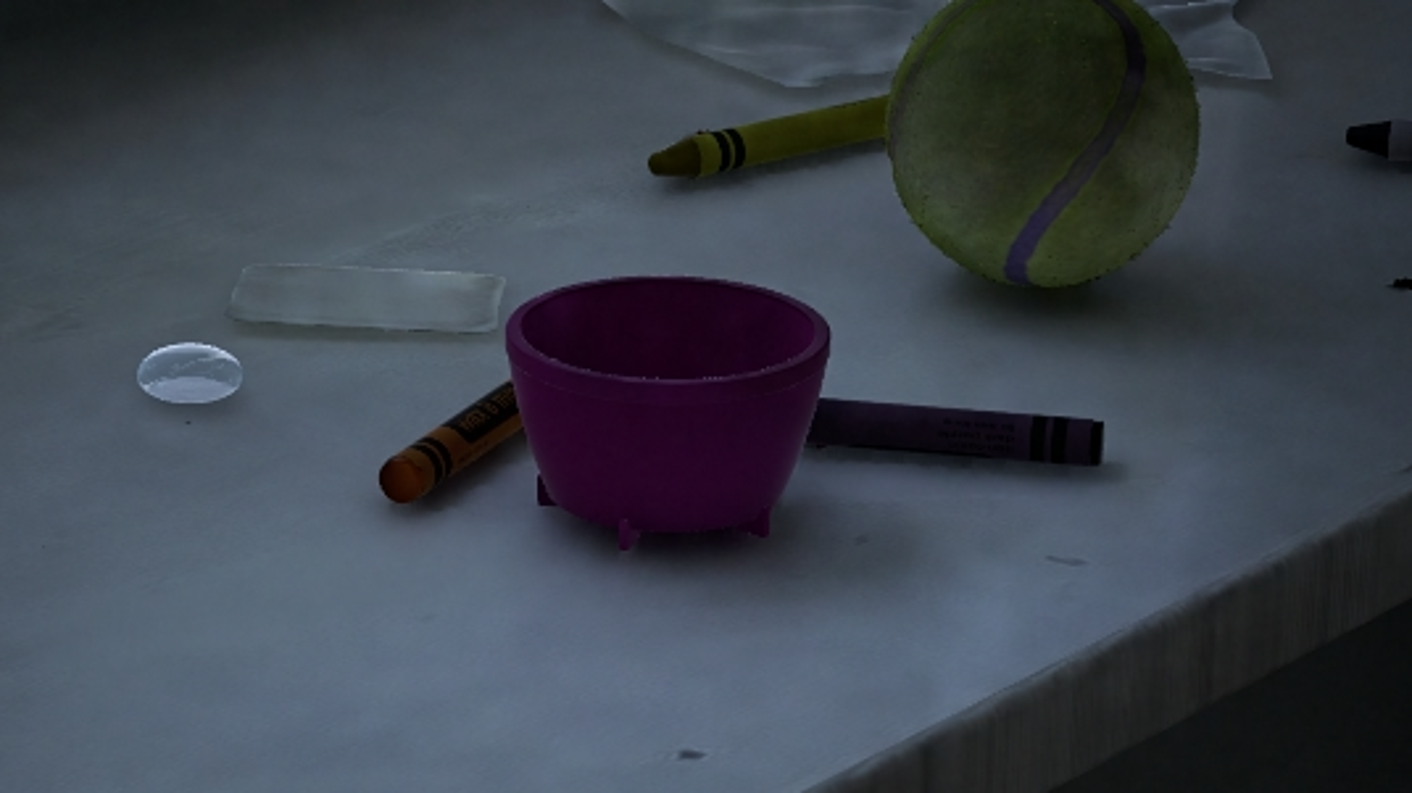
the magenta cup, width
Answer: Approx. 0.054 m
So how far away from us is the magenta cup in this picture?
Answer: Approx. 1.019 m
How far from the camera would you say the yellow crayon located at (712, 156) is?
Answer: Approx. 1.237 m
